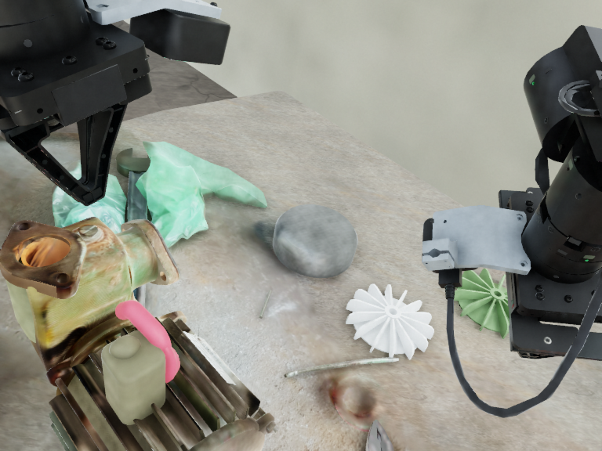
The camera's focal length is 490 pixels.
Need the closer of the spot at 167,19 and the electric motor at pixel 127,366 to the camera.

spot at 167,19

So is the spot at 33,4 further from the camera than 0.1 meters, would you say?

Yes

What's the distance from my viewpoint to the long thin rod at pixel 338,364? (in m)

0.528

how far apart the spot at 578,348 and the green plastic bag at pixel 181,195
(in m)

0.498

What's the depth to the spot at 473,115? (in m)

1.644

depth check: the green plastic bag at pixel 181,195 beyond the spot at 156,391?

Yes

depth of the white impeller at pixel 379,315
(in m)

0.578

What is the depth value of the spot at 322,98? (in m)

2.103

